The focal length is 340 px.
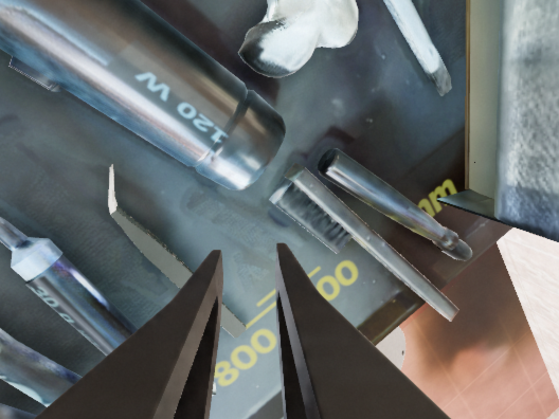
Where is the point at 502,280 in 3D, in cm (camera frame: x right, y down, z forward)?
(92.1, 29.1, 143.6)

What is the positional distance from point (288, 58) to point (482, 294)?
157.7cm

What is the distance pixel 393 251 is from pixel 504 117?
9.1 cm

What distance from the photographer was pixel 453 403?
1.553 metres

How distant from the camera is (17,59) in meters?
0.110

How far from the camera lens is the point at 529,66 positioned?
13.9cm

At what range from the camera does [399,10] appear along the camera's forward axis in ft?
0.561

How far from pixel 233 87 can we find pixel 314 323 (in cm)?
9.4

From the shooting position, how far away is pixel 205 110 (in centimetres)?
11.9

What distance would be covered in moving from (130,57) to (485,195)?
0.206 m

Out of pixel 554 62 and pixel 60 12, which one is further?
pixel 554 62

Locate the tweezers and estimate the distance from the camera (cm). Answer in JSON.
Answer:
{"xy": [165, 254], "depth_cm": 16.7}

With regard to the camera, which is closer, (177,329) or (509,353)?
(177,329)

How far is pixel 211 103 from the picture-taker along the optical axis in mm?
119

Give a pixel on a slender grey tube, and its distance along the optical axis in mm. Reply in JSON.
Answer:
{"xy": [336, 169], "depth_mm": 172}

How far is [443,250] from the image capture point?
0.726 ft

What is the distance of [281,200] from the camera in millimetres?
172

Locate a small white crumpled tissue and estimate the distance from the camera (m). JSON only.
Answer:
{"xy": [311, 6], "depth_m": 0.141}

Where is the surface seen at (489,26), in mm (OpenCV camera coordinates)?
(111, -97, 176)

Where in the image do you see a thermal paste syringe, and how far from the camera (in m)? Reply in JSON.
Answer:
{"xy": [75, 306], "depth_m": 0.149}

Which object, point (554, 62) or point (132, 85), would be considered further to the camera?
point (554, 62)

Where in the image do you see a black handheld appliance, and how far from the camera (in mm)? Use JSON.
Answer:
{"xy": [75, 37], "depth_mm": 100}
